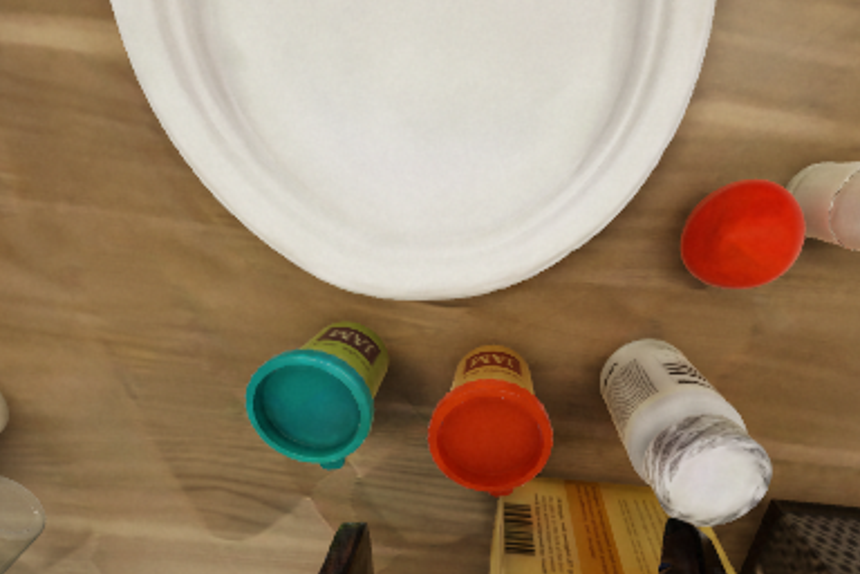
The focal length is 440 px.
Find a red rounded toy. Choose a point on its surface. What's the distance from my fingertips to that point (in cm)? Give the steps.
Where the fingertips would meet: pixel (513, 514), depth ≈ 12.9 cm
Red rounded toy: pixel (760, 247), depth ≈ 16.4 cm
Forward = object depth − fingertip depth = 16.4 − 12.9 = 3.5 cm
Right of the fingertips ≈ 9.3 cm
Down from the fingertips ≈ -8.5 cm
Straight-line distance = √(forward² + right² + down²) = √(3.5² + 9.3² + (-8.5)²) = 13.1 cm
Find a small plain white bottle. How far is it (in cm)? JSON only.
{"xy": [825, 178], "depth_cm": 17.5}
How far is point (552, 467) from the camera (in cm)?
25.4
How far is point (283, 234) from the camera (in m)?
0.188
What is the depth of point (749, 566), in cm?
27.0
